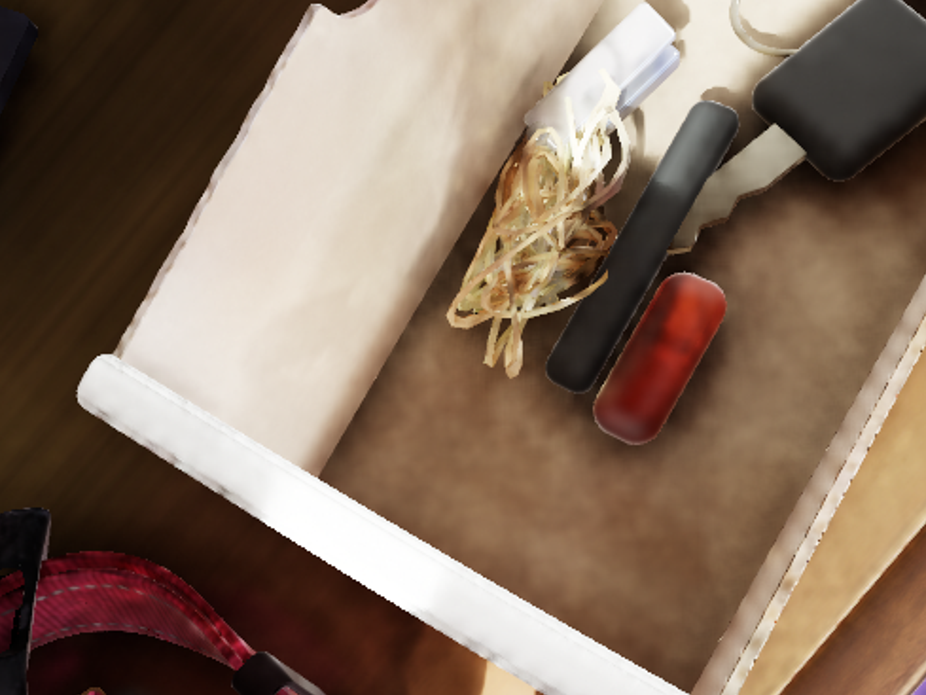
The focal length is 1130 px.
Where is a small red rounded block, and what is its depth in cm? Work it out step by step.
Position in the image: (694, 319)
Opposite edges: (614, 437), (704, 280)
Size in pixels = sqrt((704 - 614)^2 + (437 - 280)^2) = 181 px
Physical size: about 3.0 cm
Distance = focal length * physical size / size in pixels = 1130 * 3.0 / 181 = 18.7 cm
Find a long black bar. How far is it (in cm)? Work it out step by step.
Position in the image: (631, 285)
Opposite edges: (561, 388), (723, 104)
Size in pixels = sqrt((723 - 561)^2 + (388 - 104)^2) = 327 px
Physical size: about 5.8 cm
Distance = focal length * physical size / size in pixels = 1130 * 5.8 / 327 = 20.0 cm
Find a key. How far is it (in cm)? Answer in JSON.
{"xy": [858, 52], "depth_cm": 19.3}
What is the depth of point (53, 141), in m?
0.250
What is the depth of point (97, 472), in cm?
22.9
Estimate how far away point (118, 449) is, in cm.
22.9
